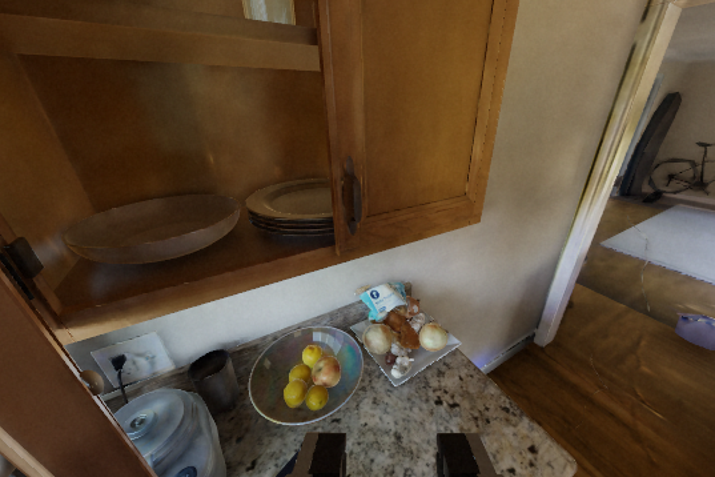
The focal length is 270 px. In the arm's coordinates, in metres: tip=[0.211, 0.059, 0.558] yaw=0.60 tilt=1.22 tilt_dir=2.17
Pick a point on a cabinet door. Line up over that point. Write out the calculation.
Cabinet door: at (412, 140)
Going straight down, the gripper lands: below the picture
Gap right in the picture ≈ 0.052 m
Gap up in the picture ≈ 0.418 m
Picture right, in the arm's axes = (cos(yaw), sin(yaw)) = (cos(0.60), sin(0.60)) = (0.825, 0.565)
Picture up, in the arm's axes = (-sin(yaw), cos(yaw)) = (-0.565, 0.825)
Move = gap right × picture right + gap up × picture up = 0.052 × (0.825, 0.565) + 0.418 × (-0.565, 0.825) = (-0.193, 0.374) m
New position = tip + move = (0.211, 0.059) + (-0.193, 0.374) = (0.018, 0.433) m
Length of the move = √((-0.193)² + 0.374²) = 0.421 m
Already lined up (within 0.02 m)? 0.421 ≥ 0.02, so no
